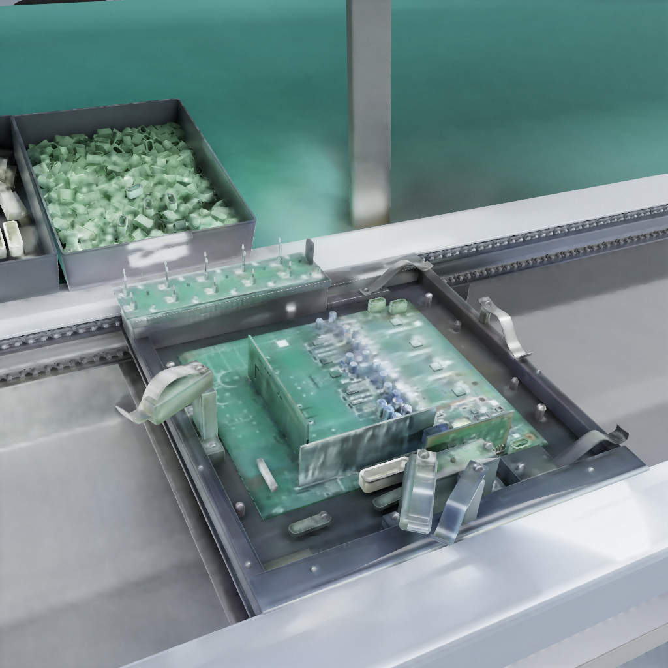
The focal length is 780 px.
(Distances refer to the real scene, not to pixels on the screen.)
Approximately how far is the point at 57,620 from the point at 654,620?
0.413m

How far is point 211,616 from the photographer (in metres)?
0.535

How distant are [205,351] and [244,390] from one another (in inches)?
2.17

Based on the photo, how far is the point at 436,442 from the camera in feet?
1.626

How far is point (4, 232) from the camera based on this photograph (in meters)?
0.674

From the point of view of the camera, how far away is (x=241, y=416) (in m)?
0.546

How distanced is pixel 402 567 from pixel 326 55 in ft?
2.495

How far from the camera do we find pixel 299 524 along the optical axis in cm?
46.5

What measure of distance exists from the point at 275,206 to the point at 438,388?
28.2 centimetres

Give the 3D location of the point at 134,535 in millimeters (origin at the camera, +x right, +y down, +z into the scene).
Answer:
(-149, 150, 587)

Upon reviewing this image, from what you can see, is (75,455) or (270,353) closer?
(270,353)

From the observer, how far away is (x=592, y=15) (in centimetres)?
128.3

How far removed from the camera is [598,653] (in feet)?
1.740

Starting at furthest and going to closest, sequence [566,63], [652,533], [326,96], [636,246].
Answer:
[566,63], [636,246], [326,96], [652,533]

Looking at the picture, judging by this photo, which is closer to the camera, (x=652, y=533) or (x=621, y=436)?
(x=652, y=533)

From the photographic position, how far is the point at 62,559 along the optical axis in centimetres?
56.5

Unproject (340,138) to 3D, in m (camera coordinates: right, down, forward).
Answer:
(0.008, -0.216, 0.869)

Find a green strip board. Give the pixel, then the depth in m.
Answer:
[289, 269], 0.637 m

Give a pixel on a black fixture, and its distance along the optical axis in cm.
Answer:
[355, 530], 47.3 cm
